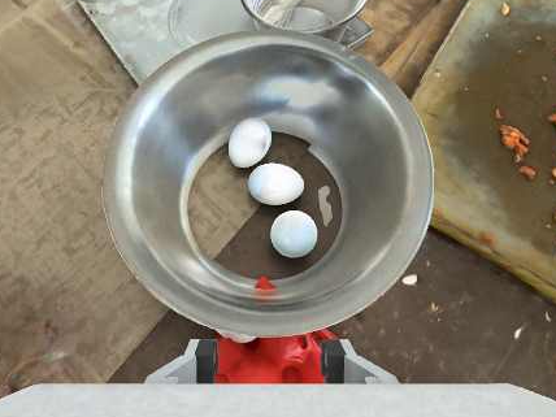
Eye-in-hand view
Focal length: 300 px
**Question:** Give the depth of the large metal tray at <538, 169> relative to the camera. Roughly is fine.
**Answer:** 0.36 m

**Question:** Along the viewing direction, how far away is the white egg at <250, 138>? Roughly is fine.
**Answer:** 0.32 m

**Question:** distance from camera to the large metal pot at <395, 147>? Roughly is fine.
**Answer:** 0.25 m

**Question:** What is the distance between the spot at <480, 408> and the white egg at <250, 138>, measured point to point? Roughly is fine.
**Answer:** 0.27 m

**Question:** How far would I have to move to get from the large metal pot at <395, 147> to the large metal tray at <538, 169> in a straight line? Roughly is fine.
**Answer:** 0.24 m

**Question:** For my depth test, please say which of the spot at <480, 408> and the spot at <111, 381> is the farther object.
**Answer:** the spot at <111, 381>

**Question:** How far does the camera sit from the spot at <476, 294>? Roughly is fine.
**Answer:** 0.33 m

